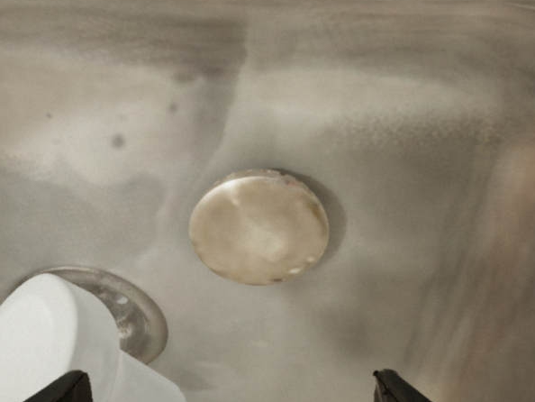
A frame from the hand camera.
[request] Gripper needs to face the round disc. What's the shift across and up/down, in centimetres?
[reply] 0.5 centimetres to the right, 0.8 centimetres up
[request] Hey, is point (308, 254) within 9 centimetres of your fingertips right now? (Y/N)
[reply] Y
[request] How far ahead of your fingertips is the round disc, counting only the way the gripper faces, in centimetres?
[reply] 6.6 centimetres
